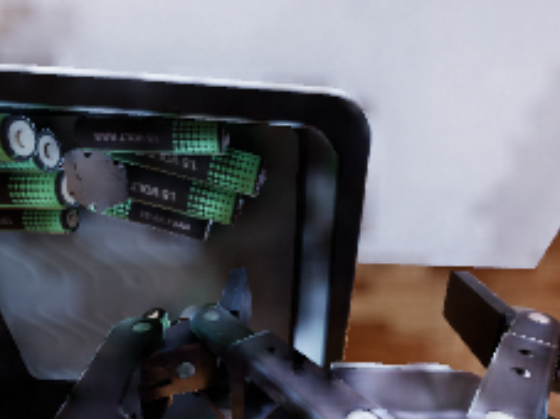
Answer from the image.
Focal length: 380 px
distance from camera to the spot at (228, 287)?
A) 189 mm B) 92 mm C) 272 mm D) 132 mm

D) 132 mm

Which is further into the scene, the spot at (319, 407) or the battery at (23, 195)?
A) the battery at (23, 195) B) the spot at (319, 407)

A) the battery at (23, 195)

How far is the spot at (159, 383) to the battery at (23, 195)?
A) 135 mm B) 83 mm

B) 83 mm

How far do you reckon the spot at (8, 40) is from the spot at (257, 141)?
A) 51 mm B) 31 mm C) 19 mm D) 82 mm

D) 82 mm

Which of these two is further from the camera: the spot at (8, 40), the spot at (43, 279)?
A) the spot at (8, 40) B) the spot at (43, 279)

B) the spot at (43, 279)

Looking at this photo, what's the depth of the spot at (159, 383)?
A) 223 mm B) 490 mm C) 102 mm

C) 102 mm

